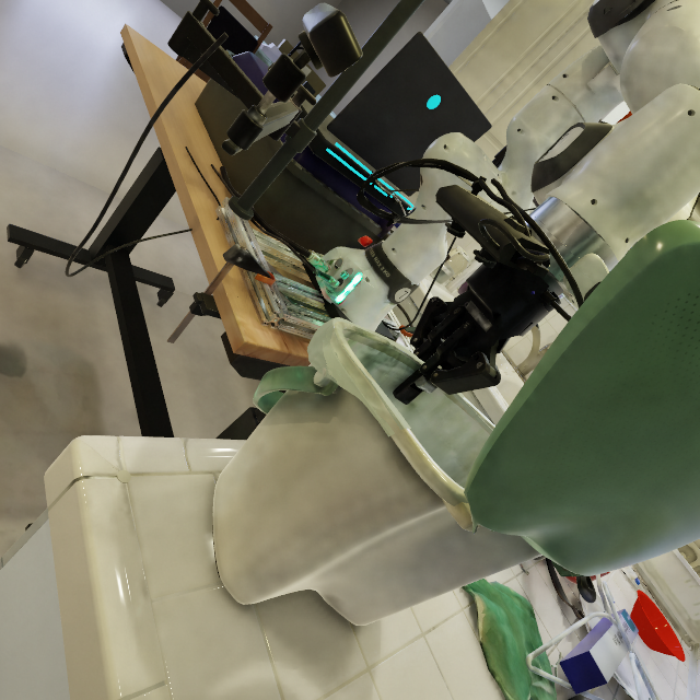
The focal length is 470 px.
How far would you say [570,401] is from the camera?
8.82 inches

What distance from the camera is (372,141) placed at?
3.589ft

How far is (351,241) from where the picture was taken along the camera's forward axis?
1.199 metres

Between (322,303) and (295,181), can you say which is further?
(295,181)

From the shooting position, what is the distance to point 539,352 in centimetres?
199.6

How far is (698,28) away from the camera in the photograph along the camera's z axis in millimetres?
508

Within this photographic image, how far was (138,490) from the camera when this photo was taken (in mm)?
403

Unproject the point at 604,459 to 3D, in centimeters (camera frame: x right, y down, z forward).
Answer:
(13.1, 5.7, 24.5)

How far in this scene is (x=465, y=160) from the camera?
31.25 inches

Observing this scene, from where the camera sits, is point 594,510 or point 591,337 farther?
point 594,510

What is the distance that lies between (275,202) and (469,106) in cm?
51.3

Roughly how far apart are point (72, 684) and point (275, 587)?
146 mm

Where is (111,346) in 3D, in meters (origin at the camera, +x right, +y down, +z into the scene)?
(-0.878, -0.014, 1.741)

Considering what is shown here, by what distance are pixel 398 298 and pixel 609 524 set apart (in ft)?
2.271

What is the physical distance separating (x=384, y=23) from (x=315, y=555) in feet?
2.621

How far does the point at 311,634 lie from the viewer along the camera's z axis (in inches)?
17.16

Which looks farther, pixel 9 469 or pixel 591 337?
pixel 9 469
